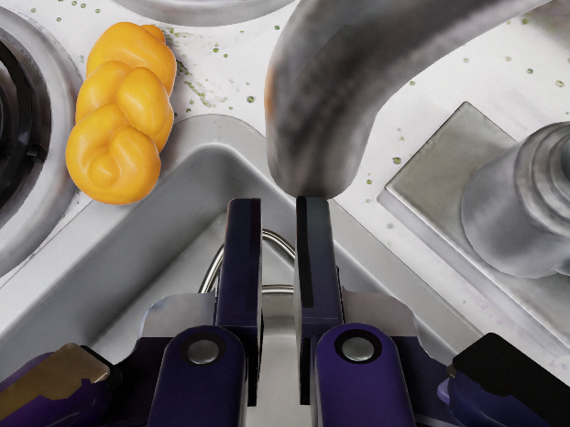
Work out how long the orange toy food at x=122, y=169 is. 75 mm
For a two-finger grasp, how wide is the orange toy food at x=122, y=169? 38 mm
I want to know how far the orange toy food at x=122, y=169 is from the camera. 235 mm
